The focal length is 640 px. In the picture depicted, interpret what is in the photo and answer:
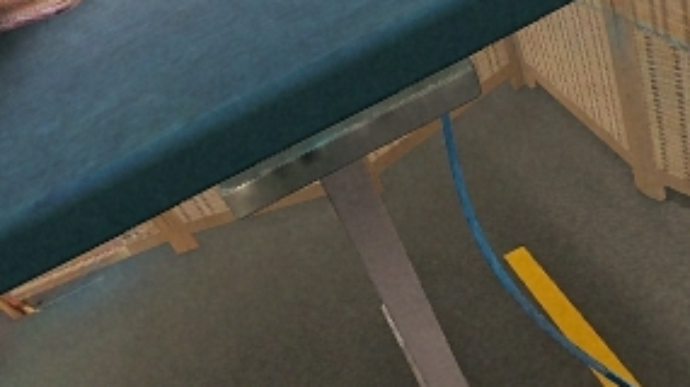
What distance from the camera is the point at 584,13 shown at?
1107mm

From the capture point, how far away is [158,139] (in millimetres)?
259

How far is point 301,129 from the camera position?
10.46 inches

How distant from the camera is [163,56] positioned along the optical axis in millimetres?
347

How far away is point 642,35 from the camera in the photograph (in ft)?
3.176

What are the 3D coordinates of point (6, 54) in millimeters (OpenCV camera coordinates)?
(-268, -110, 523)

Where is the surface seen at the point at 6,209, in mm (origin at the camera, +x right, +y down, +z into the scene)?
(-135, 7, 263)

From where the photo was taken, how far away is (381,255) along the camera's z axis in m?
0.716

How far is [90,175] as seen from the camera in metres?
0.257

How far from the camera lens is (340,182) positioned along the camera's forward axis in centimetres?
65.7

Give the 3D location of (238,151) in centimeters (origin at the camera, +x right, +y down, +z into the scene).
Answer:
(-4.3, -1.7, 26.3)

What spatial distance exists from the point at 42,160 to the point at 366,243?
1.464 ft

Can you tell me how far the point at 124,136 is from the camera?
276mm
